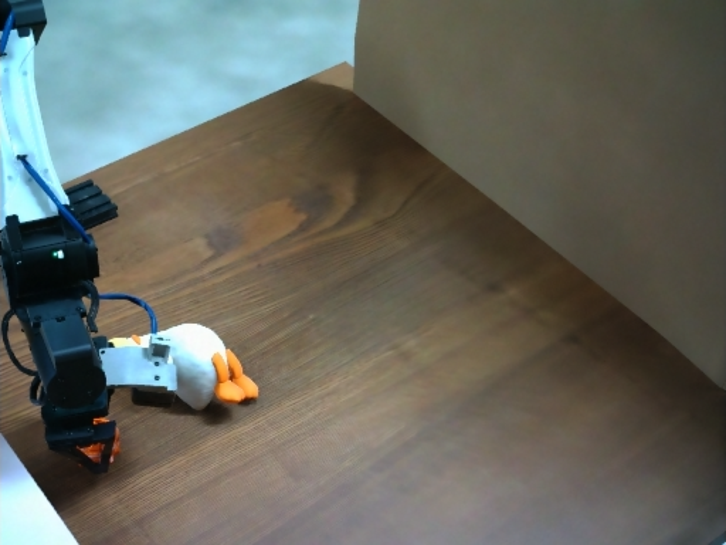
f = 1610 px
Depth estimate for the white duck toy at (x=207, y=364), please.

I'd estimate 1.70 m.

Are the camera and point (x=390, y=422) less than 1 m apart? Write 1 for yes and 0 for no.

0

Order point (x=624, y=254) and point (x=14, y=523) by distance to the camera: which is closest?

The nearer one is point (x=14, y=523).

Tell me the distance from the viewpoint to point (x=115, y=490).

Looks like 1.64 m.

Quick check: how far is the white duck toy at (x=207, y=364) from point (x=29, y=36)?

Estimated: 0.40 m.

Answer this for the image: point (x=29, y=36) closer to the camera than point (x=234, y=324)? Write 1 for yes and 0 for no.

1

